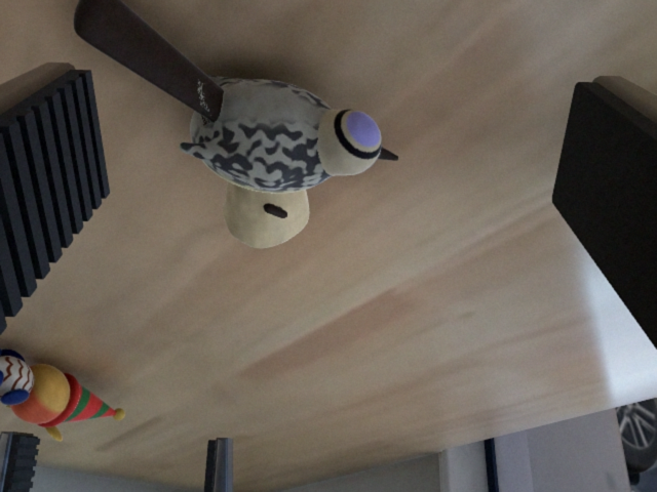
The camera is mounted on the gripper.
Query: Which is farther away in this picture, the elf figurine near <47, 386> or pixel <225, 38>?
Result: The elf figurine near <47, 386> is further.
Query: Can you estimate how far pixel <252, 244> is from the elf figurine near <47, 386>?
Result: It comes to 8.8 inches.
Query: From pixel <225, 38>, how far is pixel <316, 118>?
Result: That's roughly 1.2 inches.
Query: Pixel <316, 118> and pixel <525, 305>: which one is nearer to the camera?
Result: Pixel <316, 118> is the nearer one.
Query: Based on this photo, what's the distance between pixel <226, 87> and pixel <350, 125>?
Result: It's about 1.3 inches.
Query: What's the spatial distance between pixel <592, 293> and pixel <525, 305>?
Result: Around 1.1 inches, point to point.
